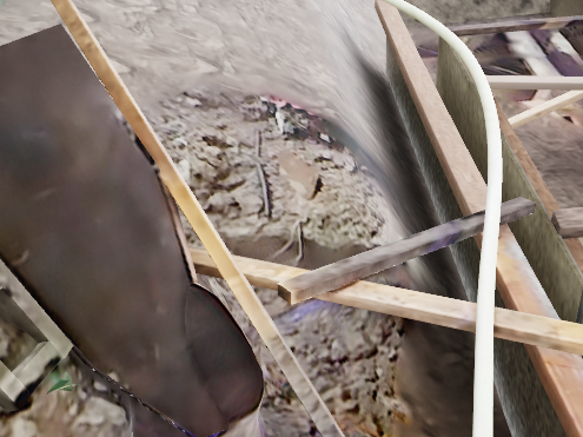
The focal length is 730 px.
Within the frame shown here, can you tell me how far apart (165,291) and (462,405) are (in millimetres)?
588

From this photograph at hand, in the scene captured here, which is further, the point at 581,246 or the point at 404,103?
the point at 404,103

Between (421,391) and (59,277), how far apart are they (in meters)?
0.66

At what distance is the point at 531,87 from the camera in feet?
6.24

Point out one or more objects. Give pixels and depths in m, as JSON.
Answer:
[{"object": "dark board", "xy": [91, 257], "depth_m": 0.916}, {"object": "wooden batten", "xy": [366, 262], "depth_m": 1.015}, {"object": "white hose", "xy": [488, 297], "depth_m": 0.925}]

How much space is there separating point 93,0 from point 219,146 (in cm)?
49.7

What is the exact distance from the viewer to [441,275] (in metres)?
1.45

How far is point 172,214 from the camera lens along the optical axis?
3.309ft

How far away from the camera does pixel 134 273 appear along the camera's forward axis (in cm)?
95.4

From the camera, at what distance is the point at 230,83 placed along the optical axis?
1.46 m

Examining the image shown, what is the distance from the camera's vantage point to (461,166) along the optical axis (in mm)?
1354

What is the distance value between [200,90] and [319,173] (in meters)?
0.29

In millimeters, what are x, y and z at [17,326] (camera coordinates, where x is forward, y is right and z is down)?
(852, -318, 126)

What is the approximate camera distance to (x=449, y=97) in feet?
7.22

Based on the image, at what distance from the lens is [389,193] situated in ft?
4.88

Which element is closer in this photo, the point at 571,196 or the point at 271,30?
the point at 271,30

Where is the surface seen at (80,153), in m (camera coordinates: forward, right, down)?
(0.928, -0.266, -0.082)

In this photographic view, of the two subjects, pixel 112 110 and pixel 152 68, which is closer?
pixel 112 110
